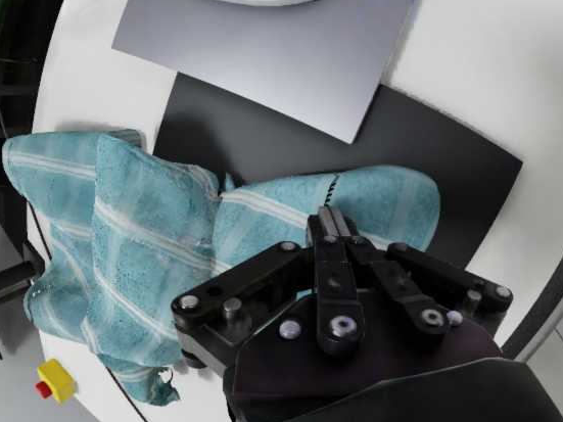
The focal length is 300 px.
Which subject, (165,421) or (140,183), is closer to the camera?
(140,183)

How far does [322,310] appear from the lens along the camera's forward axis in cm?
7.6

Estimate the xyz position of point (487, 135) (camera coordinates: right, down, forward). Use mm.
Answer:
(139, -48, 164)

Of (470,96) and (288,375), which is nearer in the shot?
(288,375)

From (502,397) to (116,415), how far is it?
712mm

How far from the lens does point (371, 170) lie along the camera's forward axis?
0.592ft

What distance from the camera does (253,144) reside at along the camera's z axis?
0.690 feet

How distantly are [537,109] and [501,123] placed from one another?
0.034m

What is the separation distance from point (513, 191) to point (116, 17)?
0.393 metres

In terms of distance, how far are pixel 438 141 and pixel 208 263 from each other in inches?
6.82

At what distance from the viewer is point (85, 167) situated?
24.2 centimetres

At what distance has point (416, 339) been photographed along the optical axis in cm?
7.0

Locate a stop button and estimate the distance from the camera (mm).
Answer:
(58, 387), 461 mm

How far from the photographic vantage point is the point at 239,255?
194 mm

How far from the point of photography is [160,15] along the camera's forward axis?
0.201 meters

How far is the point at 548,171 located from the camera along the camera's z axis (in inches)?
5.99

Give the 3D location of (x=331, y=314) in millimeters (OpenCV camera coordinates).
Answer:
(13, 27, 75)

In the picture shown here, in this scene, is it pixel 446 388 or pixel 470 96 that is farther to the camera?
pixel 470 96
